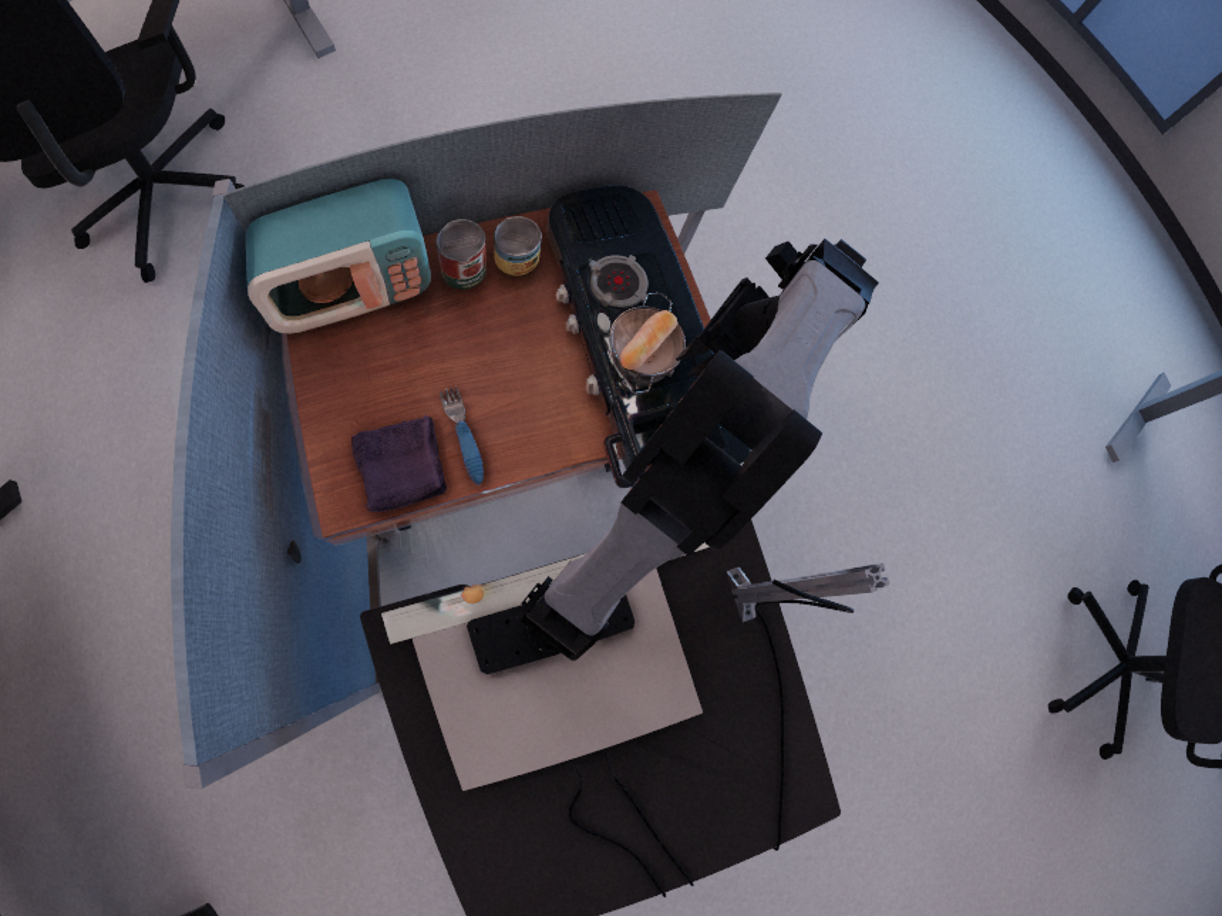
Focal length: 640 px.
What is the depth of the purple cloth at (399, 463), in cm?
81.6
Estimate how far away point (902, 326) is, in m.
1.816
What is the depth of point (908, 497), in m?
1.687
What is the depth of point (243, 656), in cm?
66.8
